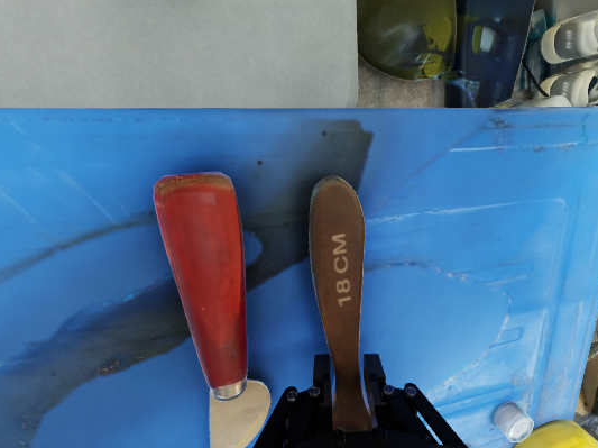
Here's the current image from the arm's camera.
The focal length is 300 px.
Distance from the claw tips to the small white cap at (x=516, y=427) is estimated at 16.5 cm.
